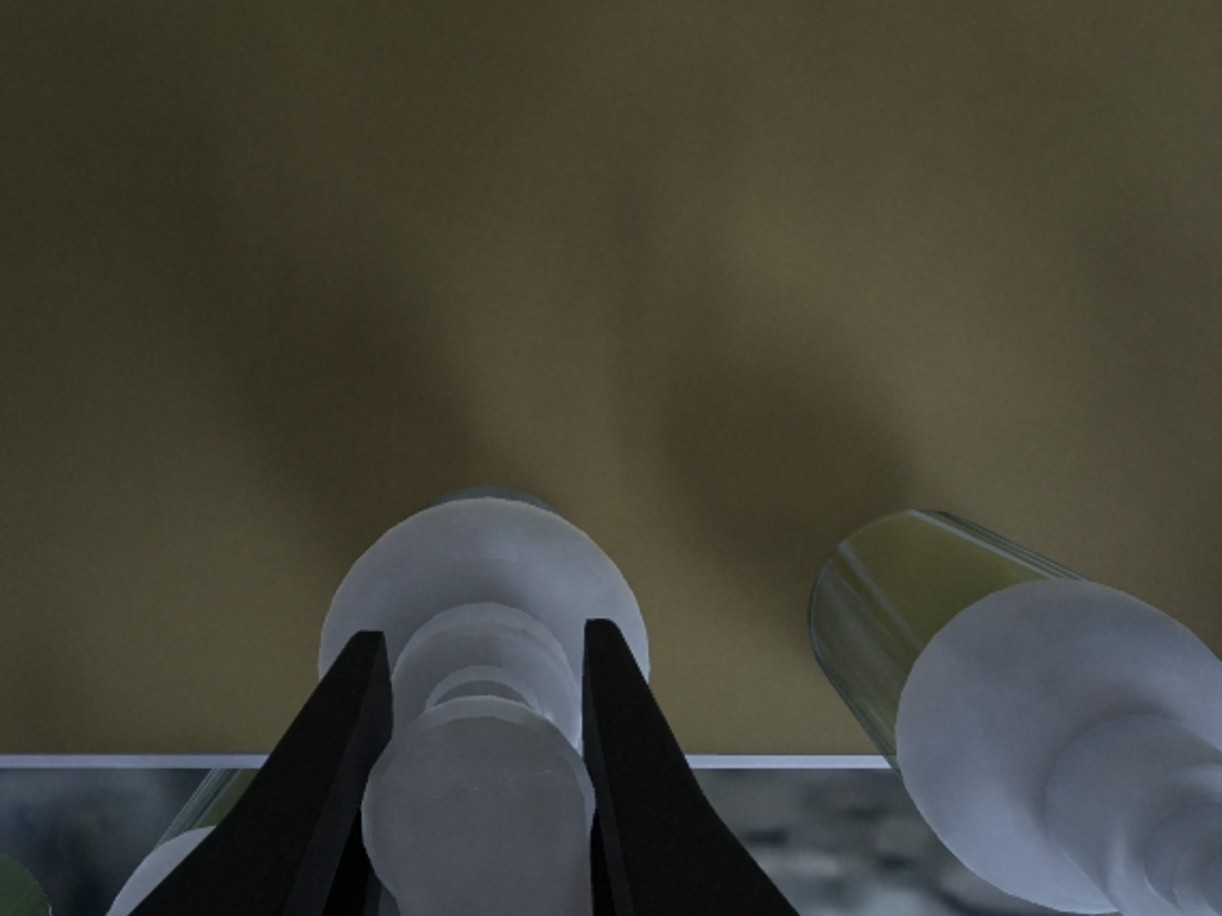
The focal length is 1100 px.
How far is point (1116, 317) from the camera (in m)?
0.26
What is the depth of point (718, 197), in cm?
25.2
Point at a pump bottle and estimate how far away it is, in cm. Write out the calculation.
Location: (1009, 645)
Opposite edges: (920, 813), (1076, 573)
Apparent size = sqrt((1076 - 920)^2 + (813 - 573)^2) = 286 px
Actual size ≈ 4.9 cm
Depth = focal length * actual size / apparent size = 1100 * 4.9 / 286 = 18.8 cm
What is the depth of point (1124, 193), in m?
0.25
